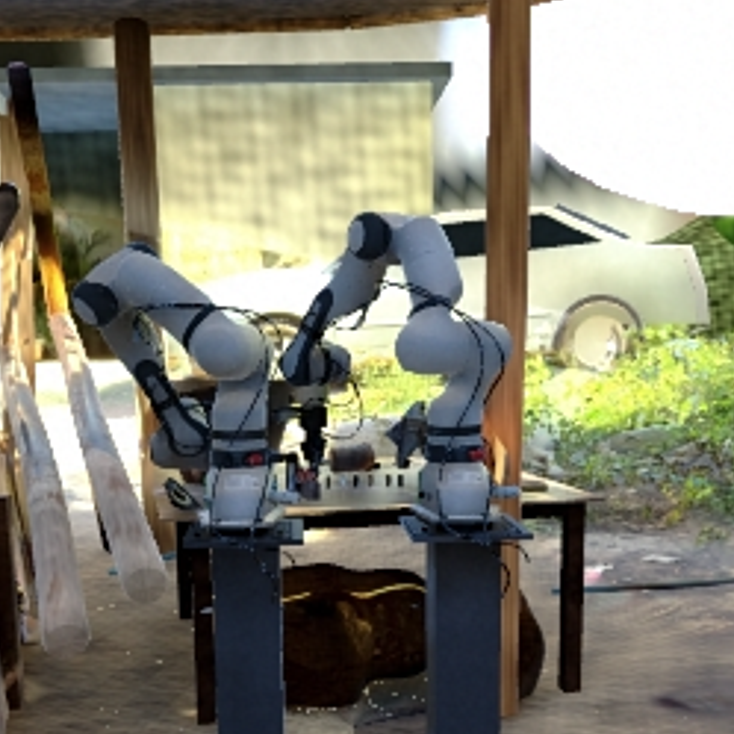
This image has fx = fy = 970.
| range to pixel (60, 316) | 10.8 ft |
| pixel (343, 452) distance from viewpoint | 9.2 ft |
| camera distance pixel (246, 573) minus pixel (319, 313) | -1.4 ft |
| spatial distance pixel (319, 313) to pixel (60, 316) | 4.4 ft |
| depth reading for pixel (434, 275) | 6.6 ft |
